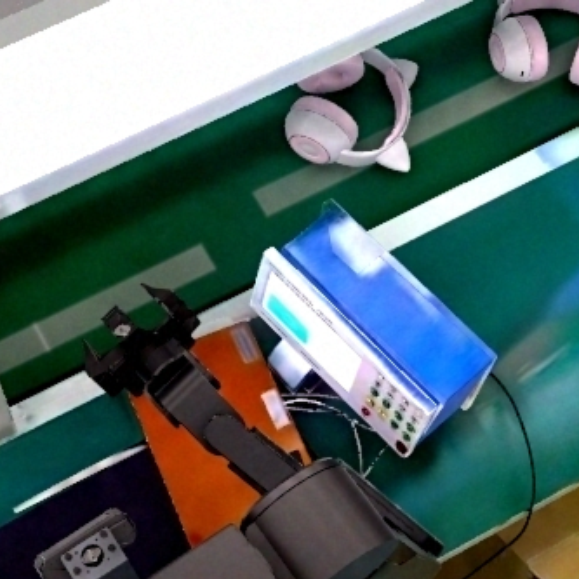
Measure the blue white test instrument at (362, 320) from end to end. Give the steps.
True size ≈ 29.4 cm
Endpoints: (285, 245), (455, 411)
Apparent size = √((455 − 285)² + (411 − 245)²) = 238 px
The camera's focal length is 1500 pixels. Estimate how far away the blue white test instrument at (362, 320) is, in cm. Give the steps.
Depth = focal length × true size ÷ apparent size = 1500 × 29.4 ÷ 238 = 185.3 cm
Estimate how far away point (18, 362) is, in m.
1.989
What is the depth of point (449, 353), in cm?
181.4
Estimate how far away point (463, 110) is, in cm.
215.9
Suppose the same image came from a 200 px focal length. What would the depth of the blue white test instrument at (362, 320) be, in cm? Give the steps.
Depth = focal length × true size ÷ apparent size = 200 × 29.4 ÷ 238 = 24.7 cm
